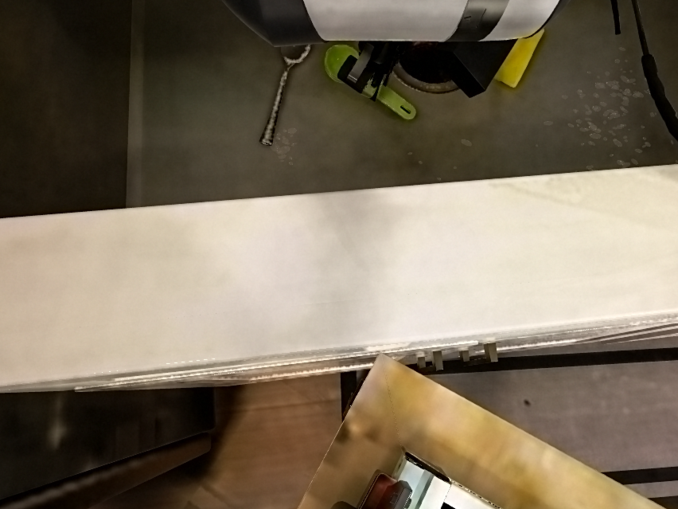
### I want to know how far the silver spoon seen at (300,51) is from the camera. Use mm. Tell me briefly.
The silver spoon seen at (300,51) is at a depth of 553 mm.

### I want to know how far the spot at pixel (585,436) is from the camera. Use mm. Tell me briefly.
The spot at pixel (585,436) is at a depth of 1038 mm.

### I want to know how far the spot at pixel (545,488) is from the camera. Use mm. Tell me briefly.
The spot at pixel (545,488) is at a depth of 371 mm.

